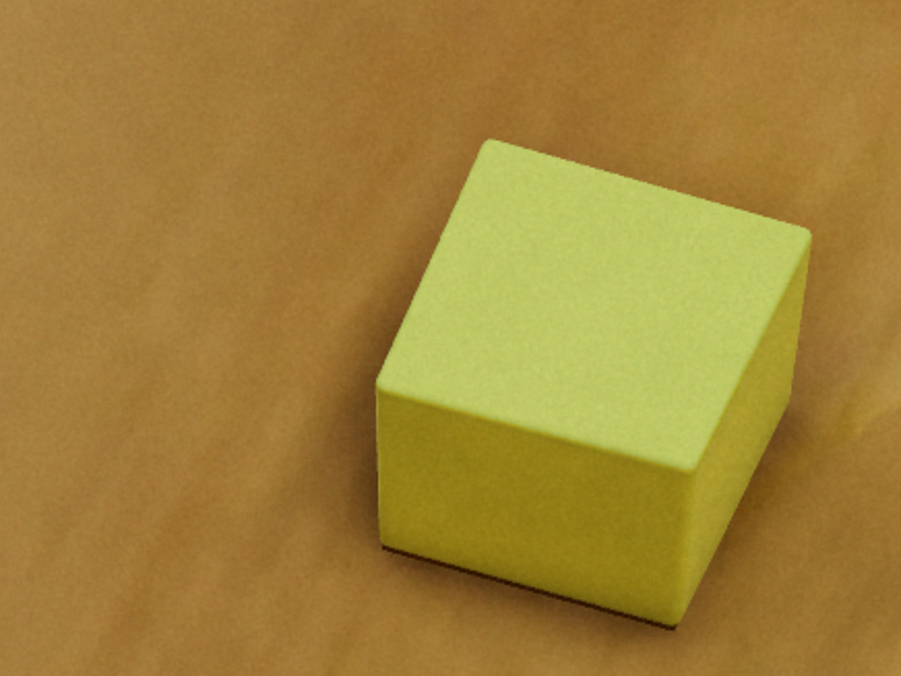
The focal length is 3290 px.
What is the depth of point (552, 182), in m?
0.316
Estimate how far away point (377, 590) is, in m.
0.325
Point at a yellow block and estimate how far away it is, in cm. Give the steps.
Location: (521, 426)
Edges: (526, 589), (642, 182)
Size in the image = √((642 - 526)² + (589 - 182)²) = 423 px
Actual size ≈ 4.1 cm
Depth = focal length · actual size / size in the image = 3290 · 4.1 / 423 = 31.9 cm
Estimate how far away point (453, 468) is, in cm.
31.1
